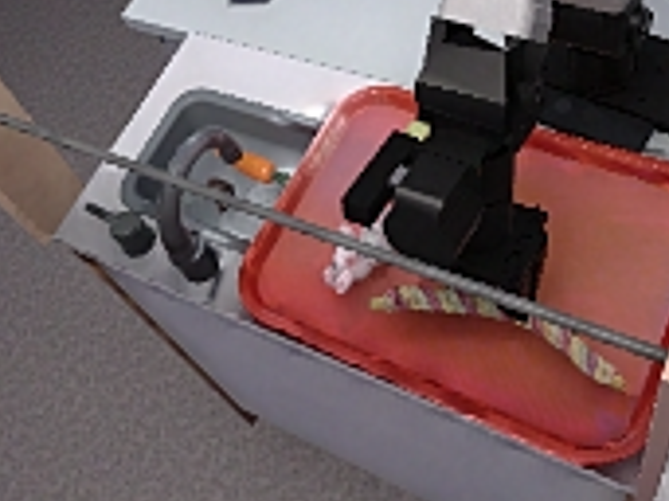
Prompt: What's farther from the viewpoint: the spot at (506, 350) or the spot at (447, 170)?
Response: spot at (506, 350)

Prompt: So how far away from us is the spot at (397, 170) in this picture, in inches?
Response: 29.0

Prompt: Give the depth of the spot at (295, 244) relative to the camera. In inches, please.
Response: 36.1

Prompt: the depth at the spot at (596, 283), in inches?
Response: 32.6

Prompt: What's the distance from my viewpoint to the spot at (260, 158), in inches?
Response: 40.5

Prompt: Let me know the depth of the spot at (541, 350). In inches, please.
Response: 31.9

